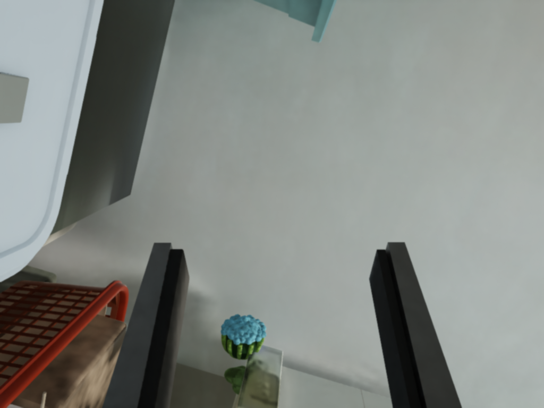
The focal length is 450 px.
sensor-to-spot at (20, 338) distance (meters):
0.294
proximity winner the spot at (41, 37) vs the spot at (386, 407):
spot at (41, 37)
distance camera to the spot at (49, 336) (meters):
0.289
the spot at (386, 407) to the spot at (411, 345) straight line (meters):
0.419
